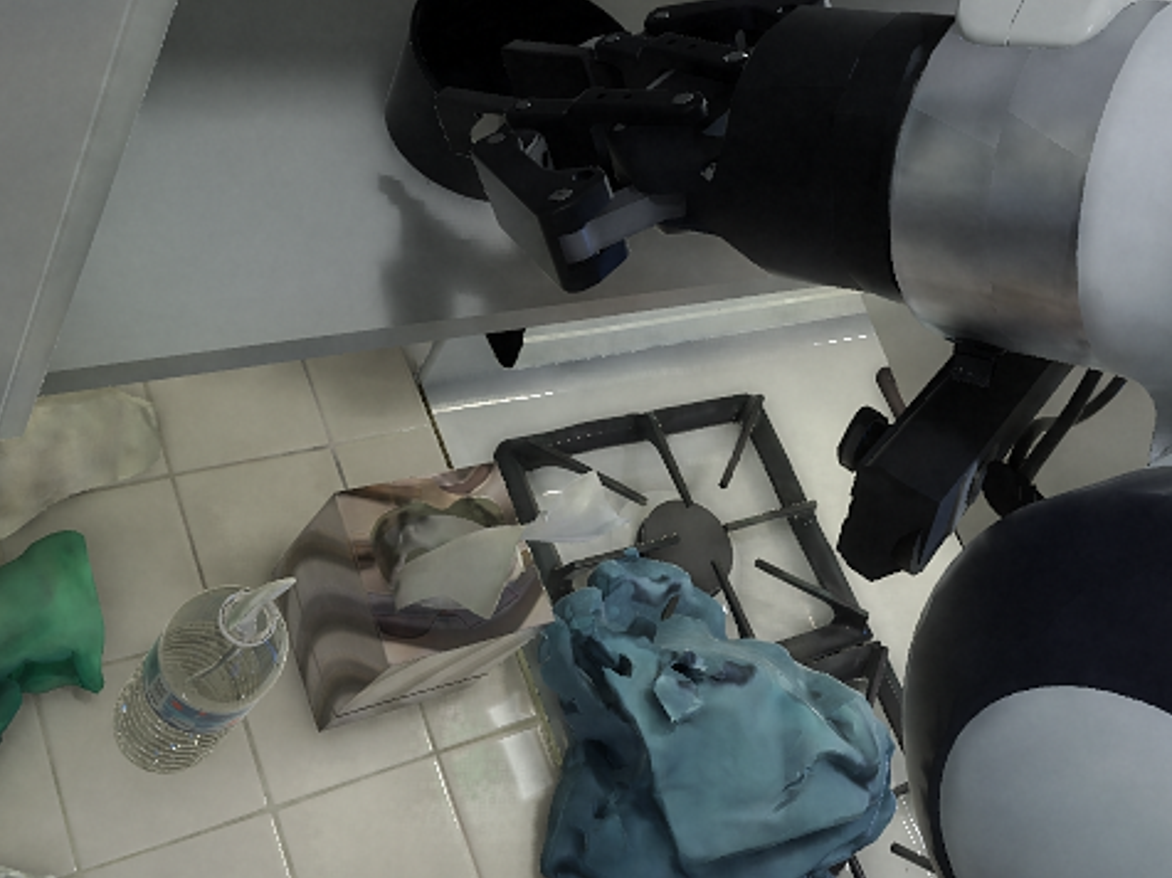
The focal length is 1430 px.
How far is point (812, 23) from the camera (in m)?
0.363
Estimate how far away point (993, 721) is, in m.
0.234
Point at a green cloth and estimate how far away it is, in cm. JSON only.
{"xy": [35, 603], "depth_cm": 80.1}
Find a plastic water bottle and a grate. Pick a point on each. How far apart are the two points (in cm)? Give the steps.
Plastic water bottle: at (225, 684), depth: about 71.5 cm
Grate: at (536, 447), depth: about 105.8 cm
Gap in the image plane: about 15.7 cm
Depth gap = 105.8 - 71.5 = 34.3 cm
Distance = sqrt(gap in the image plane^2 + depth gap^2) = sqrt(15.7^2 + 34.3^2) = 37.7 cm
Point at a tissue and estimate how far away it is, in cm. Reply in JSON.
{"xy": [479, 588], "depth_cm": 76.6}
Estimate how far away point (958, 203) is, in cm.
31.5
